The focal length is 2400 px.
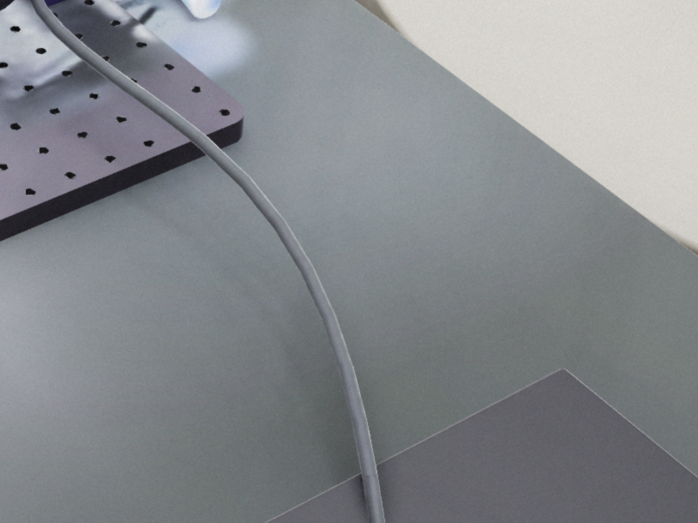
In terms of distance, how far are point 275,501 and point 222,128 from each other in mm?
268

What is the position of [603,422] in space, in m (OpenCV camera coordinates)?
(0.120, 0.076, 1.134)

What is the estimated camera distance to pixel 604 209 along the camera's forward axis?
129.7 centimetres

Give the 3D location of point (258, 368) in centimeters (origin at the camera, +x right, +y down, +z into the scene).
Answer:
(-4.4, 5.2, 117.4)

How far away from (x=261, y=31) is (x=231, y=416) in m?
0.327

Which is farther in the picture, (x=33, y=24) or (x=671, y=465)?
(x=33, y=24)

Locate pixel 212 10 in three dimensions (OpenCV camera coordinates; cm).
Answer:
(-8.0, -14.6, 139.9)

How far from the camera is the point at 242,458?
1.125 m

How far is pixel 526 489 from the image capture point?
1.095 meters

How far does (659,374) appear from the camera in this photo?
1.198m

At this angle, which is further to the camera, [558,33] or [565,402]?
[558,33]

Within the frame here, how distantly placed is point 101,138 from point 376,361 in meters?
0.209

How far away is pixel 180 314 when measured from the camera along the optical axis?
1199 millimetres

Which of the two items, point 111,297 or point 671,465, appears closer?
point 671,465

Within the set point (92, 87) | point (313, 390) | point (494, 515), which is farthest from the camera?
point (92, 87)

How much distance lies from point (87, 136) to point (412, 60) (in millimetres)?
212

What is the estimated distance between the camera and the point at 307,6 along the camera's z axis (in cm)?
142.2

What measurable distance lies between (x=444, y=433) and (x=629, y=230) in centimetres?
21.9

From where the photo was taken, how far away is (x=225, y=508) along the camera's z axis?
1.098 m

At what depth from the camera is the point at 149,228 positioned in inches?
49.17

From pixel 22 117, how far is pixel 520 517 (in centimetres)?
38.0

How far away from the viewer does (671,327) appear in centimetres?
122.6

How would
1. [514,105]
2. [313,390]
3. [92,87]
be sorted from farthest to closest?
[514,105] → [92,87] → [313,390]
